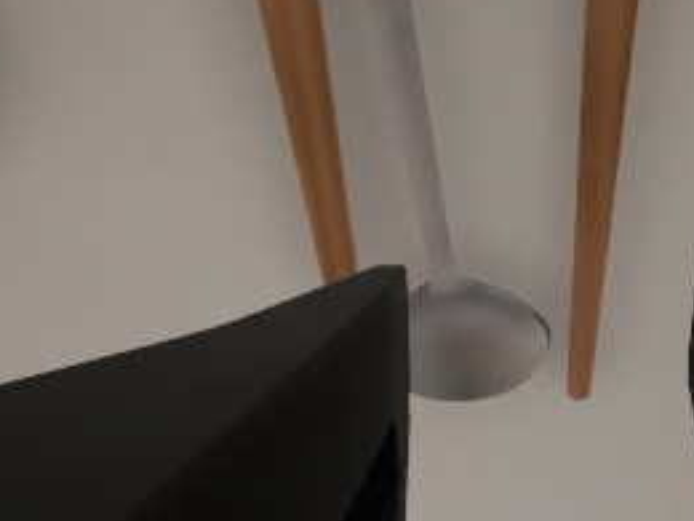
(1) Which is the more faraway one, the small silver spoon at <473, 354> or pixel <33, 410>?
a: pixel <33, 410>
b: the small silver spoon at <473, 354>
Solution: b
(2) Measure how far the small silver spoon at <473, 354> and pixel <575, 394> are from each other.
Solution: 0.021 m
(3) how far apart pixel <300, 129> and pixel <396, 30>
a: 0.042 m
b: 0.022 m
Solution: b
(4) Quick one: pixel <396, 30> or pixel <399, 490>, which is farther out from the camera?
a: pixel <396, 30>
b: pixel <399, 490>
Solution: a
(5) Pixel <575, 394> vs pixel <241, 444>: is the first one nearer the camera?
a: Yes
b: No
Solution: b
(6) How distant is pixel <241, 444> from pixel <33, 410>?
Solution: 0.008 m
